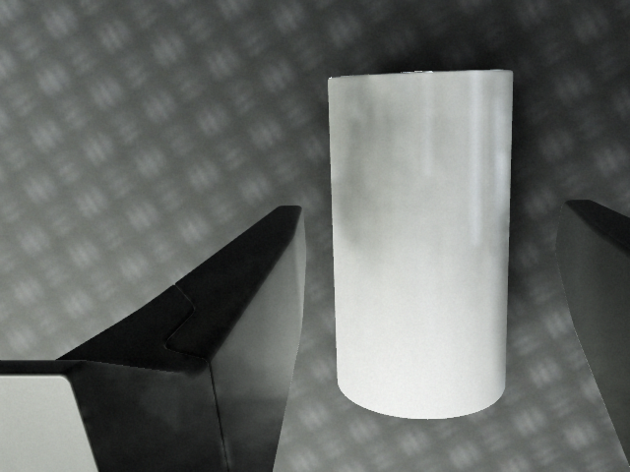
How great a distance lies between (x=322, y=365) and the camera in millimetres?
148

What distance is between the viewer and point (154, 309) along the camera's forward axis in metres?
0.074

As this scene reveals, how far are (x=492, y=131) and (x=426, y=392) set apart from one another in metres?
0.045

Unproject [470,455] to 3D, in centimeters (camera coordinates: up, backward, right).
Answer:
(-5.0, -15.0, 3.5)

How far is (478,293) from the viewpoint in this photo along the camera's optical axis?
11.1cm

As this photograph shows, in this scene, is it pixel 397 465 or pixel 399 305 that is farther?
pixel 397 465

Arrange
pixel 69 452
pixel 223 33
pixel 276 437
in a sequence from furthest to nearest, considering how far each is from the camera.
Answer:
pixel 223 33 → pixel 276 437 → pixel 69 452

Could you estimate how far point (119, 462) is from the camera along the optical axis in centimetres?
4.6

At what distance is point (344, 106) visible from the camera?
110 millimetres

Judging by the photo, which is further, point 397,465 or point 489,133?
point 397,465

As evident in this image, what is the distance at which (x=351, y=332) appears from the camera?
0.118 m

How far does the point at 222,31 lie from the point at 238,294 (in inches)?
2.99

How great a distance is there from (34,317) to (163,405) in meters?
0.110

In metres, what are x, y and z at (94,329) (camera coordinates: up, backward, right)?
(-0.021, -0.150, -0.050)

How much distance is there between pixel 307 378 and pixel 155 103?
0.226ft

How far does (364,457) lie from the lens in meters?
0.152

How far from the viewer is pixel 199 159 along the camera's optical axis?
0.460 ft
